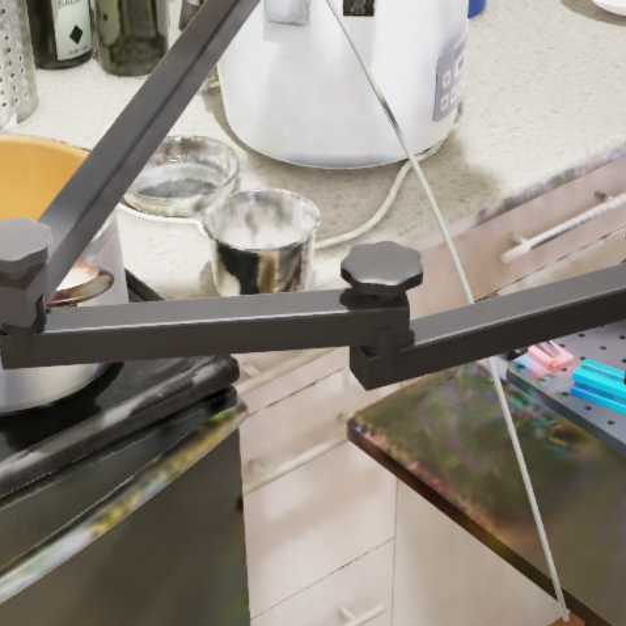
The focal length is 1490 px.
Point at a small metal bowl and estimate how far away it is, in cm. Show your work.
Location: (273, 224)
Opposite edges: (209, 244), (314, 237)
Apparent span = √((314 - 209)² + (244 - 237)²) = 105 px
Actual span ≈ 9.3 cm
Depth = focal length · actual span / apparent span = 1490 · 9.3 / 105 = 132.0 cm
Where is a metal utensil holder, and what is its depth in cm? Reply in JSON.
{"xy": [24, 105], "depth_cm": 168.0}
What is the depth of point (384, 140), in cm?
151.4
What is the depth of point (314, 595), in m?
1.72
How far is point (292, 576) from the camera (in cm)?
168.0
